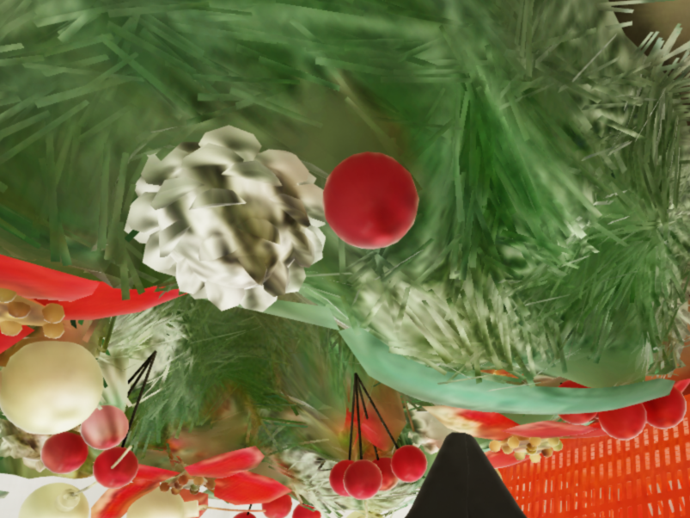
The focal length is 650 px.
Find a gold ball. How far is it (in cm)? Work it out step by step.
Pixel: (43, 374)
Edges: (43, 340), (43, 434)
Size in the image = 434 − 340 = 94 px
Physical size ≈ 2.3 cm
Depth = focal length × physical size / size in the image = 650 × 2.3 / 94 = 15.9 cm
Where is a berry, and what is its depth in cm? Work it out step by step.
Pixel: (383, 200)
Edges: (334, 169), (406, 233)
Size in the image = √((406 − 334)² + (233 − 169)²) = 96 px
Physical size ≈ 1.7 cm
Depth = focal length × physical size / size in the image = 650 × 1.7 / 96 = 11.5 cm
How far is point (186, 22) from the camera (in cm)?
11.6
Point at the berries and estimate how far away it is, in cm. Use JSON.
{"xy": [361, 472], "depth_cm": 22.8}
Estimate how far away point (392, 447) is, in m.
0.267
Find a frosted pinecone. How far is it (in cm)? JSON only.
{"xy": [197, 225], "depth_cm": 12.0}
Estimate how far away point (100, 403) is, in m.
0.207
